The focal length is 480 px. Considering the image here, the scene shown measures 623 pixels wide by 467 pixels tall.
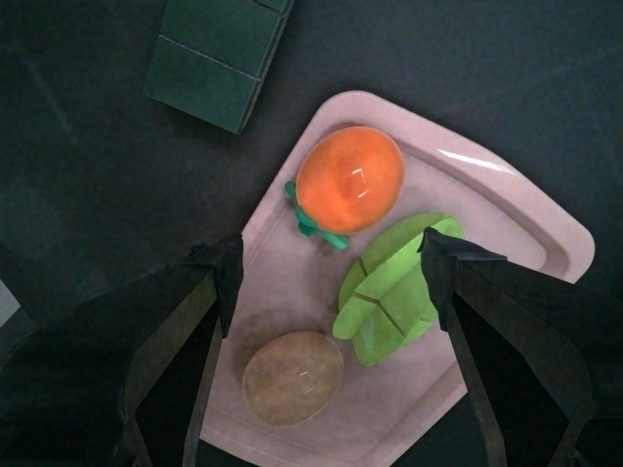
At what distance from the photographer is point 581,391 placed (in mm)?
72

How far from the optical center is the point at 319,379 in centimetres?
22.5

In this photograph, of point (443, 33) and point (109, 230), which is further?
point (109, 230)

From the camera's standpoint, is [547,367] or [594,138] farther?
[594,138]

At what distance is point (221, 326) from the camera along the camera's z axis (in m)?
0.129

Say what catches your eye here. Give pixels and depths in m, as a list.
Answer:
- brown oval toy (302, 387): 0.224 m
- tomato (356, 168): 0.179 m

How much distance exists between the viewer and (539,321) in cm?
8.3

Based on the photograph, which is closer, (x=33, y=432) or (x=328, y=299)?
(x=33, y=432)

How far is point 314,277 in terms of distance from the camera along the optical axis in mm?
244

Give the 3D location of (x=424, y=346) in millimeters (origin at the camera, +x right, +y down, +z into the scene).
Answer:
(62, 62, 262)

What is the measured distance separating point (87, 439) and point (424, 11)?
0.607 ft

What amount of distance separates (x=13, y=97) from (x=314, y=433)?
23.9 centimetres

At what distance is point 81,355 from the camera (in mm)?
74

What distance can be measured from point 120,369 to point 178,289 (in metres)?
0.031

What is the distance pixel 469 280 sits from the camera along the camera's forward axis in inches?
4.42

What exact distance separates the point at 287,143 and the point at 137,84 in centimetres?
6.8

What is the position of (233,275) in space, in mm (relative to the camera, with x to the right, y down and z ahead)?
(-22, 12, 134)

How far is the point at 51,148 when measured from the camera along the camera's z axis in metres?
0.218
